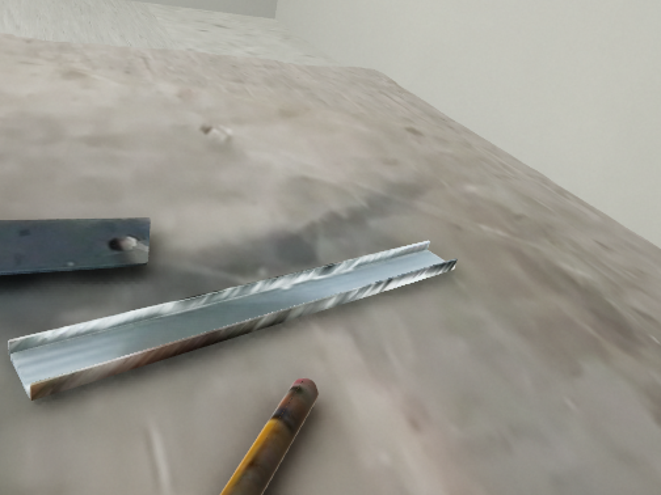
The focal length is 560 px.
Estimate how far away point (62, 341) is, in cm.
16.4
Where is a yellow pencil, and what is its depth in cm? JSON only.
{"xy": [261, 457], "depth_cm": 13.7}
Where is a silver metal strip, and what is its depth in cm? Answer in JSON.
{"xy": [95, 360], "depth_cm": 16.0}
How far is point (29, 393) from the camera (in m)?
0.15
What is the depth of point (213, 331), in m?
0.17
